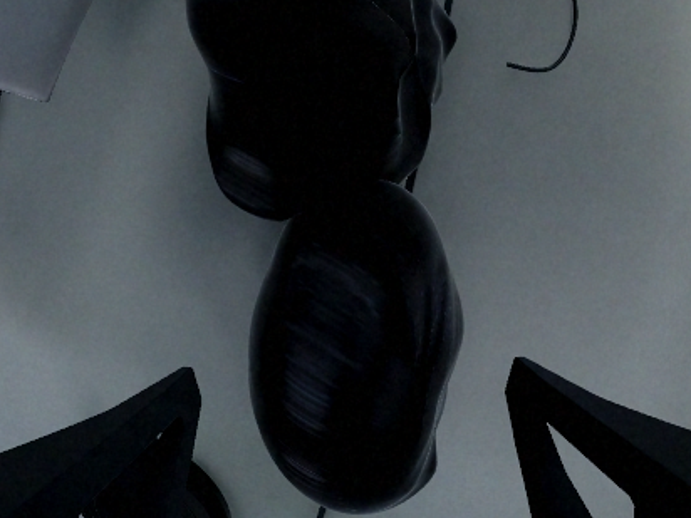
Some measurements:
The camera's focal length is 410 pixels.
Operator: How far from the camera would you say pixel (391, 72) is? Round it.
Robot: 11cm
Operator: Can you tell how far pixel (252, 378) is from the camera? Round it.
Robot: 12cm
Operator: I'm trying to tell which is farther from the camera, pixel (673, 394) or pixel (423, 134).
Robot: pixel (673, 394)
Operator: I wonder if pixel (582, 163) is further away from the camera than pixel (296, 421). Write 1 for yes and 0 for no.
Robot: 1
